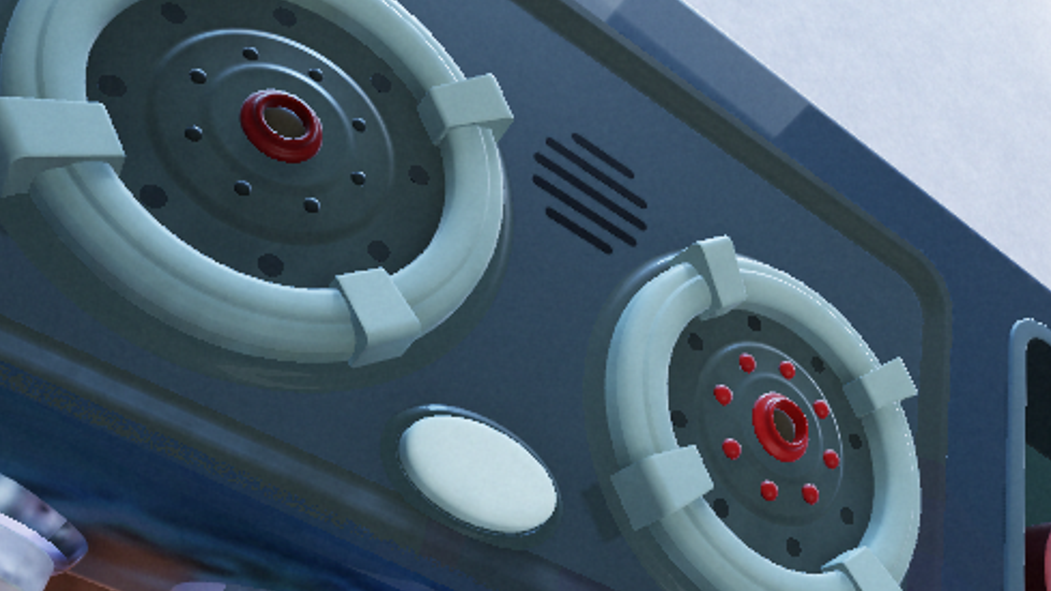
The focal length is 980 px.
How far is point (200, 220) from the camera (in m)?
0.154
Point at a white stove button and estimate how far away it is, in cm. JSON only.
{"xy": [482, 454], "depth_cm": 16.5}
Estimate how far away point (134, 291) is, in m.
0.141
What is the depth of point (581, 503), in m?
0.178
